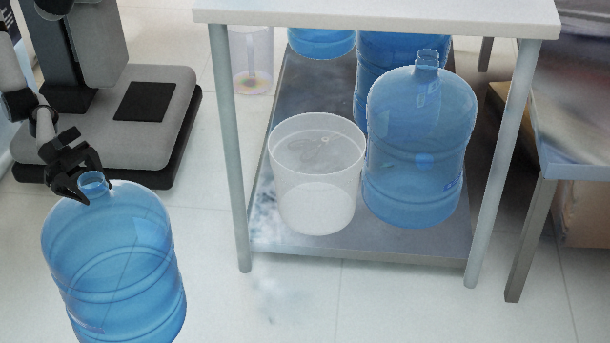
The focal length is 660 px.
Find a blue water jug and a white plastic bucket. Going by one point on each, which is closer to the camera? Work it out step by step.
Blue water jug: at (99, 259), depth ≈ 128.5 cm
White plastic bucket: at (320, 159), depth ≈ 187.5 cm
Depths: 128.5 < 187.5
Closer to the camera: blue water jug
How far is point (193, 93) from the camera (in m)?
2.236
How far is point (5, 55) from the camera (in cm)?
133.2
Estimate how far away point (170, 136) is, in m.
1.960
